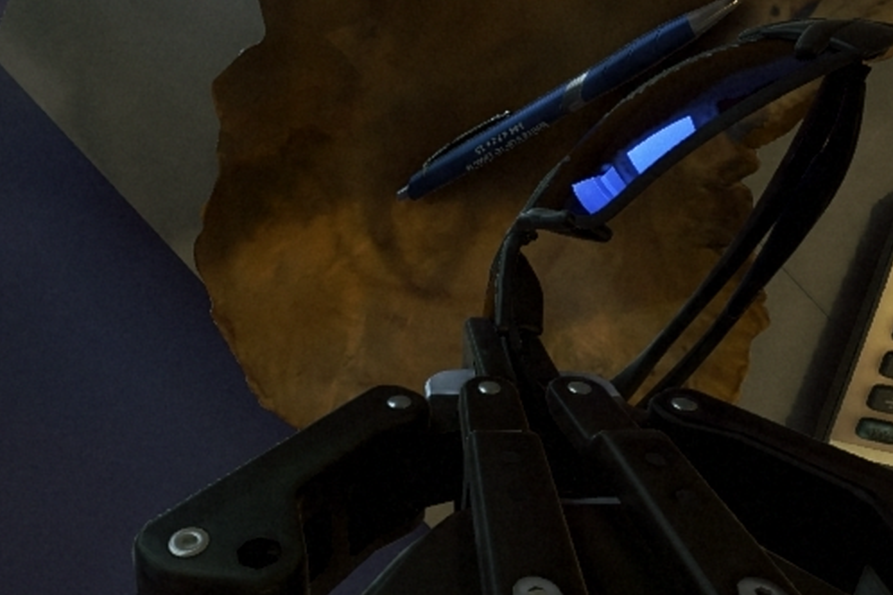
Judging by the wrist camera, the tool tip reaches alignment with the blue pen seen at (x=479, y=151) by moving up.
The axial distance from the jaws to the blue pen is 10.9 cm.
